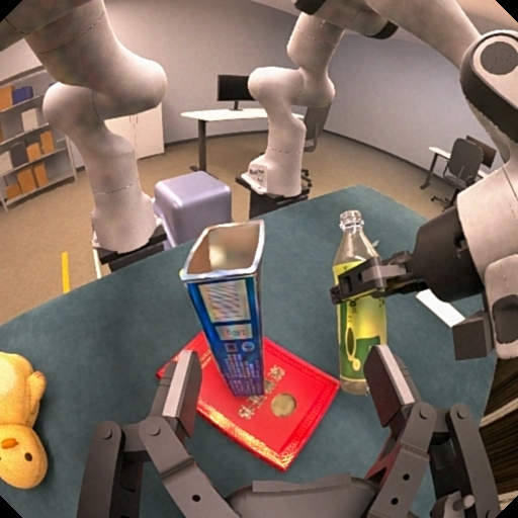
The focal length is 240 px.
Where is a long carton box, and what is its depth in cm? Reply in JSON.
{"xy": [236, 346], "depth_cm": 18.8}
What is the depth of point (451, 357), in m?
0.335
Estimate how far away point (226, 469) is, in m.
0.212
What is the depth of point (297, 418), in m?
0.263
